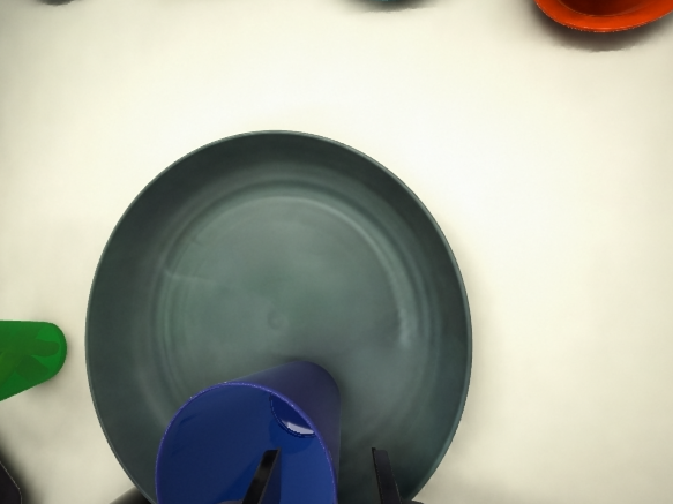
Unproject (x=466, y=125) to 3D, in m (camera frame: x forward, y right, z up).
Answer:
(0.190, 0.090, 0.087)

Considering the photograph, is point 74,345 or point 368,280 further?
point 74,345

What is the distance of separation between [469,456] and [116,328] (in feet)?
0.84

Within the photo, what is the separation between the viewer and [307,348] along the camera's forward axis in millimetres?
191

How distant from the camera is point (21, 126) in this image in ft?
0.93

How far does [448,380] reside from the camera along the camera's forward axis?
0.502ft

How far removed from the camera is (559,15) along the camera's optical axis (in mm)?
173

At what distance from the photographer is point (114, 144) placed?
255 mm

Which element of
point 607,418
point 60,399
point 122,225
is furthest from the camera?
point 60,399

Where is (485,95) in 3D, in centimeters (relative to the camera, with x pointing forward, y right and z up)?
(18.9, 10.3, 10.8)

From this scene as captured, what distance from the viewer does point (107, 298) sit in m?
0.20

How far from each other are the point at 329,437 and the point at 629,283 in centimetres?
19.2

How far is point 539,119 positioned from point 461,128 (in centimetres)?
4.9

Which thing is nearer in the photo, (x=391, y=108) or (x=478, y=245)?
(x=478, y=245)

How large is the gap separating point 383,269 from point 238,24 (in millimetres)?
240

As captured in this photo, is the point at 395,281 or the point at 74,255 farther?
the point at 74,255

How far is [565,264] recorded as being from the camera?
169mm

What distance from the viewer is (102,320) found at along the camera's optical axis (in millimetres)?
201

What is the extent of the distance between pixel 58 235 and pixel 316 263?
0.25 meters

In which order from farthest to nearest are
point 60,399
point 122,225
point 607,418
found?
1. point 60,399
2. point 122,225
3. point 607,418

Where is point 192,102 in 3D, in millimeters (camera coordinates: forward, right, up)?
(241, -122, 127)

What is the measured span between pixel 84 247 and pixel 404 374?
0.943ft

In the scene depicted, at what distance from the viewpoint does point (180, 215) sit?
21.6cm
